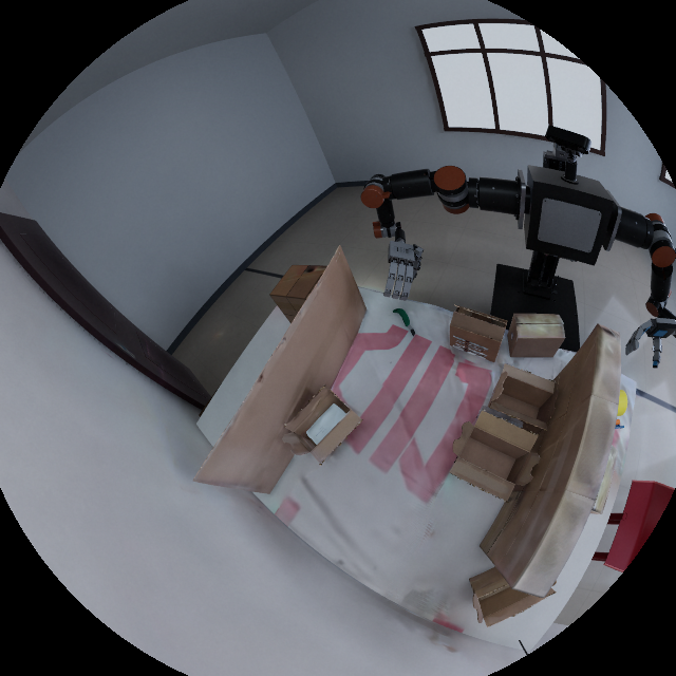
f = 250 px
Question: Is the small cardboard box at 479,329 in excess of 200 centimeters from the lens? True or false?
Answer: False.

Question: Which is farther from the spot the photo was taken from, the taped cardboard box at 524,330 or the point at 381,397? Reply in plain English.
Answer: The point at 381,397 is deeper.

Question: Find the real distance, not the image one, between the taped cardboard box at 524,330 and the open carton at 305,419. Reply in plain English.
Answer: Around 87.5 centimeters, point to point.

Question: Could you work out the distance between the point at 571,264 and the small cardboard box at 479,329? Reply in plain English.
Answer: I'd say 172.1 centimeters.

